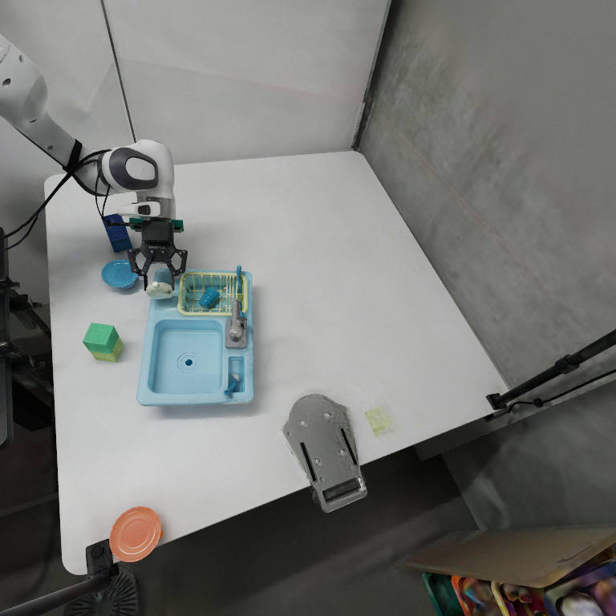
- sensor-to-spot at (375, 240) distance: 1396 mm
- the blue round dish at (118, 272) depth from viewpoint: 1081 mm
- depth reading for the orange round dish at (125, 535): 764 mm
